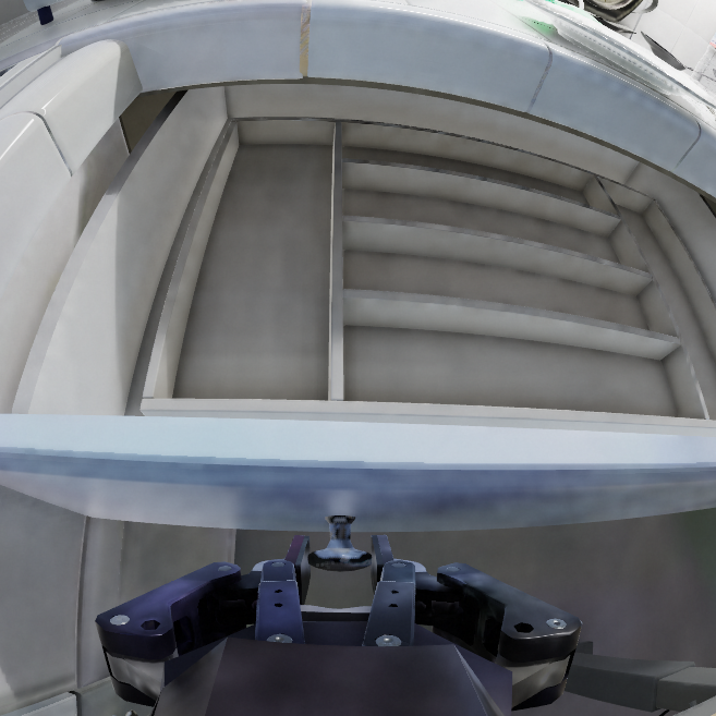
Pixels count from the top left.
What's the z-distance of the white plate at pixel x=574, y=33 from the camera? (Unit: m)
Answer: Approx. 0.246 metres
Which one is deeper in the image, point x=76, y=336 or point x=495, y=391?
Answer: Point x=495, y=391
Of point x=191, y=492 and point x=399, y=86, which is a longer way from the camera?
Answer: Point x=399, y=86
Please tell me the depth of point x=368, y=218 as seen from the camera. (Unit: m)
Answer: Approx. 0.301 metres
What's the depth to point x=653, y=190? (Unit: m)
Answer: Approx. 0.439 metres
depth from camera for point x=502, y=356
(Unit: m)
Answer: Approx. 0.288 metres
